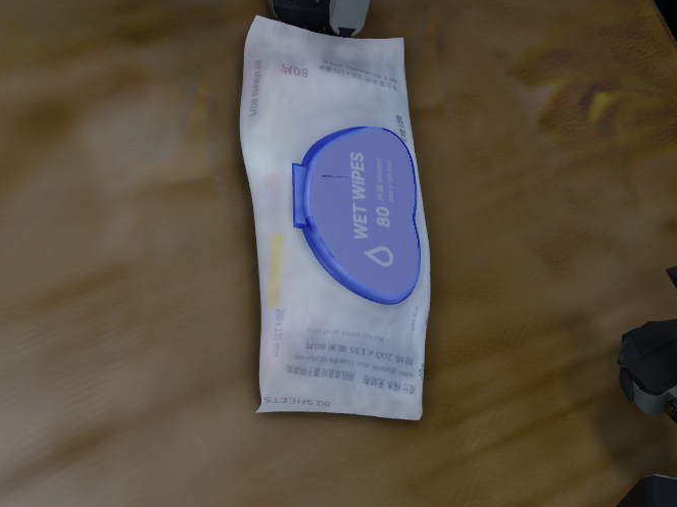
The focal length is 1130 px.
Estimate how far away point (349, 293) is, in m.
0.63
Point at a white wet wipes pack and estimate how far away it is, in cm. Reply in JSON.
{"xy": [361, 260], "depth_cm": 62.9}
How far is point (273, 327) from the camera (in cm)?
61.9
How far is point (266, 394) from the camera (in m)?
0.62
